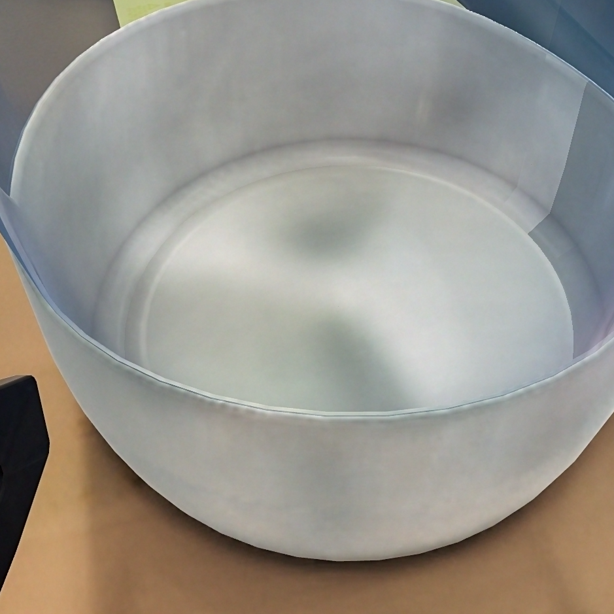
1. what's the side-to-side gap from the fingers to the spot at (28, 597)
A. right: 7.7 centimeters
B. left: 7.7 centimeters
B
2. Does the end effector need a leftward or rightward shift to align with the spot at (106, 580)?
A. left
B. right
A
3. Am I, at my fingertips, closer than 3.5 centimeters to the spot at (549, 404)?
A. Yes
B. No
B
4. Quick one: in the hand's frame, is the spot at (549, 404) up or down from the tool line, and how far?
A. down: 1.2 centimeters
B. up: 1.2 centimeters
A
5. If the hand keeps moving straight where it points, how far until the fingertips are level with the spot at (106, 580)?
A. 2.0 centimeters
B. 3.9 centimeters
B
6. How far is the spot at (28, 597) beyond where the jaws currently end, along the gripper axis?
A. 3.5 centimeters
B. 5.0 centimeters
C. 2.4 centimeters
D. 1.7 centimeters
A
